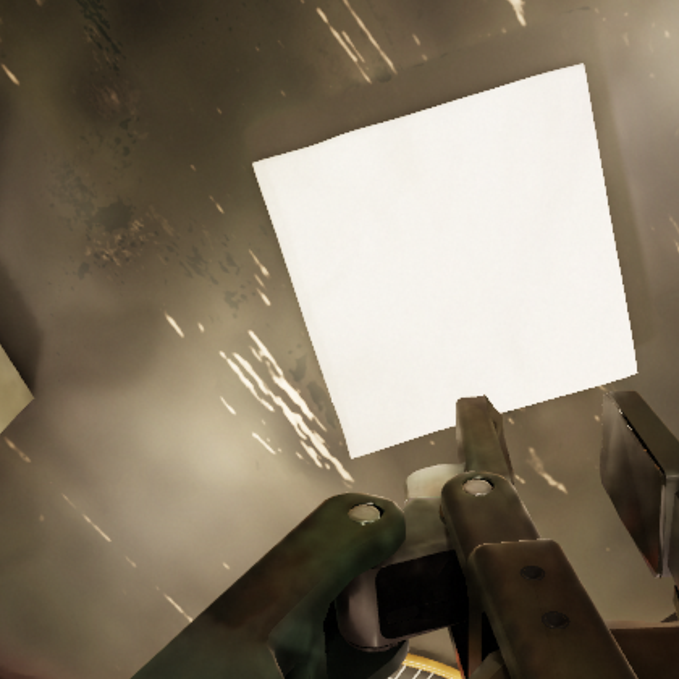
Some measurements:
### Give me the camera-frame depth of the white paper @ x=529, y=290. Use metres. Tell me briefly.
It's 0.417 metres away.

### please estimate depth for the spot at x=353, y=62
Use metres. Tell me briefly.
0.385 metres.

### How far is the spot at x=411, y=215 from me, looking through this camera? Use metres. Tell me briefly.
That's 0.404 metres.

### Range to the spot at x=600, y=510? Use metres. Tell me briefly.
About 0.458 metres from the camera.

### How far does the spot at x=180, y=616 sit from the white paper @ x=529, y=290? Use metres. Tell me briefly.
Close to 0.278 metres.

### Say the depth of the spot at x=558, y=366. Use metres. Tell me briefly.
0.430 metres or so.

